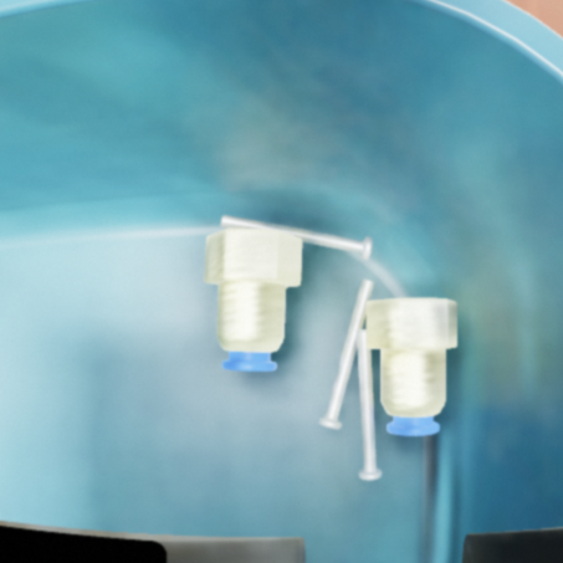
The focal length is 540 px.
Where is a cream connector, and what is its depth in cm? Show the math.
Position in the image: (255, 252)
Endpoints: (252, 228), (252, 371)
Size in pixels = 371 - 228 = 143 px
Physical size: about 2.6 cm
Distance from the camera = focal length * physical size / size in pixels = 540 * 2.6 / 143 = 9.8 cm
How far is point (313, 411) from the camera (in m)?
0.11
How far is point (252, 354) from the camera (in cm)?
10.0
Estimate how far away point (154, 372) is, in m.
0.11
